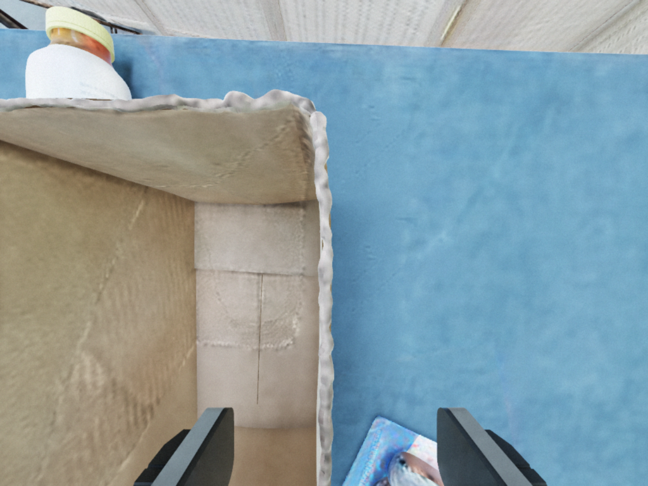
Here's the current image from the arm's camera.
> Looking at this photo, what's the depth of point x=497, y=12?
0.531 metres
> Need to know the nearer one: point x=636, y=45 or point x=289, y=328.
point x=289, y=328
> Please verify whether the lens is less than 0.4 metres from point x=629, y=41. True or false?
false
